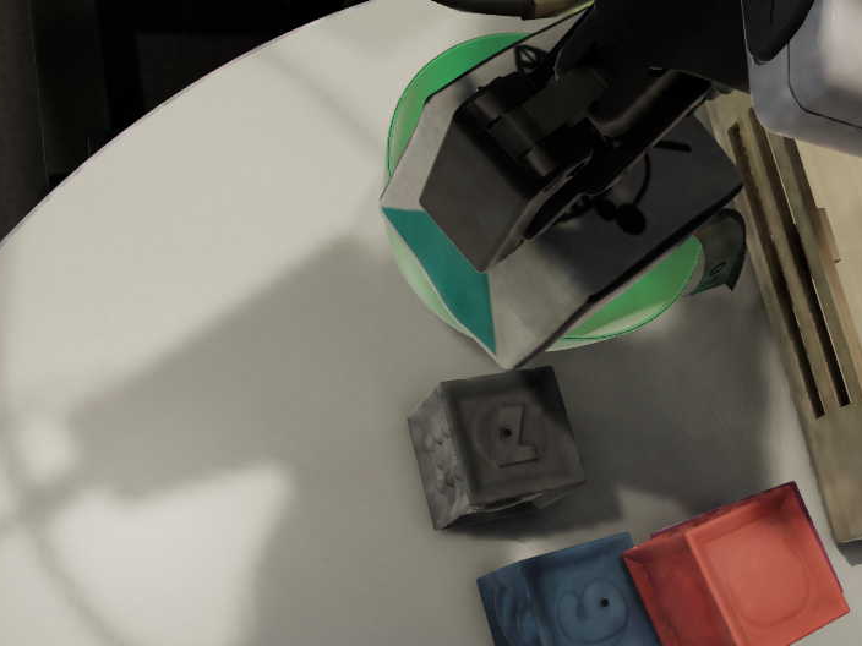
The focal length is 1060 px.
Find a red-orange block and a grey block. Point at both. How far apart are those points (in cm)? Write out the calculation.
Red-orange block: at (785, 585), depth ≈ 40.7 cm
Grey block: at (494, 427), depth ≈ 45.2 cm
Offset across the image ≈ 12.4 cm
Depth offset = 45.2 - 40.7 = 4.5 cm
Total distance = √(offset across the image² + depth offset²) = √(12.4² + 4.5²) = 13.2 cm
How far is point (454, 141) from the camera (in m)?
0.243
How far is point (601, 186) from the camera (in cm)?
27.7
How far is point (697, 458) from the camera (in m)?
0.539
